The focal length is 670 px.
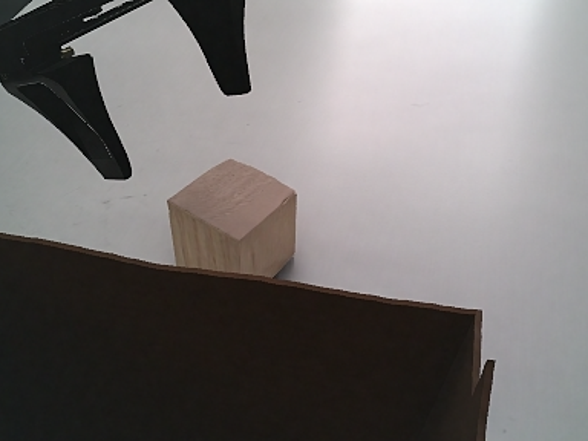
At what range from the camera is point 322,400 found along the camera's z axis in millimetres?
188

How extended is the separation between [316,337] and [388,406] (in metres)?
0.034

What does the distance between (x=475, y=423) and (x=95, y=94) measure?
10.32 inches

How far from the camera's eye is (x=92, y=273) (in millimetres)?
164

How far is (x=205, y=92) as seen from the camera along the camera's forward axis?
61.0cm

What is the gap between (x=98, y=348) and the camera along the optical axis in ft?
0.610

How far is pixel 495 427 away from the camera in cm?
36.8

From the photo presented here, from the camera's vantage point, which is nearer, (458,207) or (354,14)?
(458,207)

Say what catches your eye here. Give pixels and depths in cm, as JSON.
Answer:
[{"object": "wooden cube block", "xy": [261, 207], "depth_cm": 40.8}]

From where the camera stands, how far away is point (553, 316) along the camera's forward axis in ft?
1.402

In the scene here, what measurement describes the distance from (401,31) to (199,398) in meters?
0.588

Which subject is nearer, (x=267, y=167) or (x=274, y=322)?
(x=274, y=322)

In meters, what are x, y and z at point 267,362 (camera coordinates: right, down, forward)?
(-0.007, 0.038, 0.179)

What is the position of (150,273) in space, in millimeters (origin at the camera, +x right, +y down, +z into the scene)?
(-34, 13, 161)

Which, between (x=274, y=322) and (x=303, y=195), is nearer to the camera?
(x=274, y=322)

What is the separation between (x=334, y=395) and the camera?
185 millimetres

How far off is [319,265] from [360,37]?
1.083 feet

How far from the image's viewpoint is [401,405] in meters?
0.184
